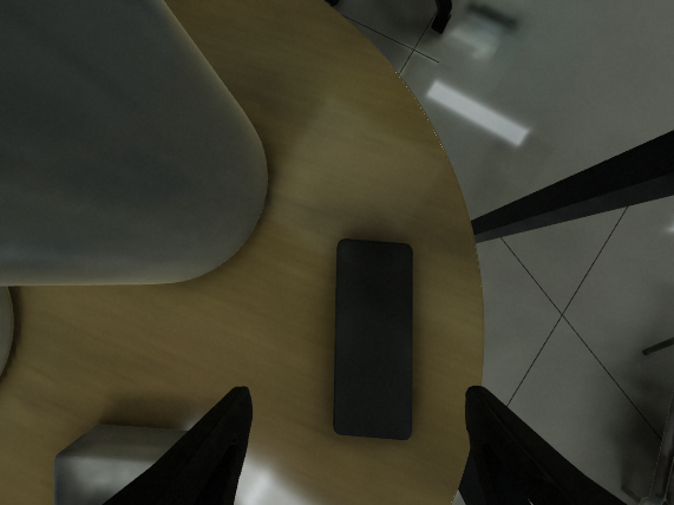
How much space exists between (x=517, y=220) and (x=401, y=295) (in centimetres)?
41.1

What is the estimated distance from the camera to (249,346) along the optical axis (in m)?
0.189

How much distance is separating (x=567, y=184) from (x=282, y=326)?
1.357 ft

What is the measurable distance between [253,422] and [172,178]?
0.163 metres

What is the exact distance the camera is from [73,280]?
111 millimetres

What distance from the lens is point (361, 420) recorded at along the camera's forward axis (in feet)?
0.544

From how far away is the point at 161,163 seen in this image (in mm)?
95

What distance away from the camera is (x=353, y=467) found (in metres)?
0.179

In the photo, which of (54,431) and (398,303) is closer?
(398,303)

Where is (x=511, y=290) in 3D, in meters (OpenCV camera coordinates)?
(0.529, 0.116, 0.845)

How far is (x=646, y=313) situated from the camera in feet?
2.687

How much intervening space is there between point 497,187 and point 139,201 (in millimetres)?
981

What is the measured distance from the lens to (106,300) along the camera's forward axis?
197mm

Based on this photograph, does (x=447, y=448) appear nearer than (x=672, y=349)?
Yes

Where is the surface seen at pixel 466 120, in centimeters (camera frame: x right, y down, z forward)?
(41.8, -42.2, 89.3)

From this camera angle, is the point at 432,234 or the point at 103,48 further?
the point at 432,234

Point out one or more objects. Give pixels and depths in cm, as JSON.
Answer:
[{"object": "black slim box", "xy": [364, 301], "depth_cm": 17.1}]

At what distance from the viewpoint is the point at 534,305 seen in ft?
2.750
